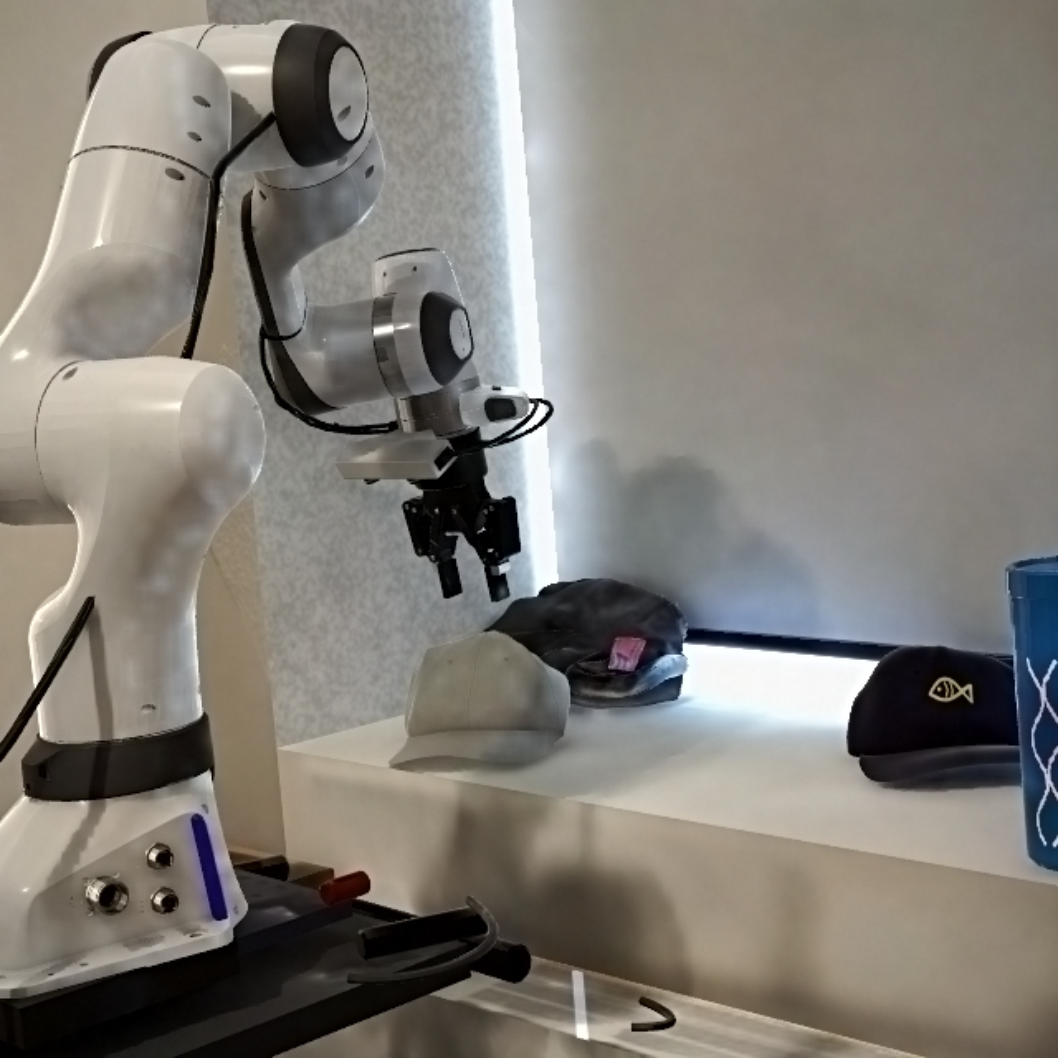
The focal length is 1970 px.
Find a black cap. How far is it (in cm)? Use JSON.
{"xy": [919, 703], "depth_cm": 172.7}
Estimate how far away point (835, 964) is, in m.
1.534
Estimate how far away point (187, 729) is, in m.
1.321
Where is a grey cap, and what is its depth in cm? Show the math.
Position in the image: (511, 711)
Endpoints: (408, 697), (570, 695)
Apparent size = sqrt((570 - 408)**2 + (697 - 695)**2) = 162 px
Actual size ~ 16.6 cm
Distance from the camera = focal length * actual size / apparent size = 1970 * 16.6 / 162 = 201.9 cm
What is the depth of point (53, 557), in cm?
228.4
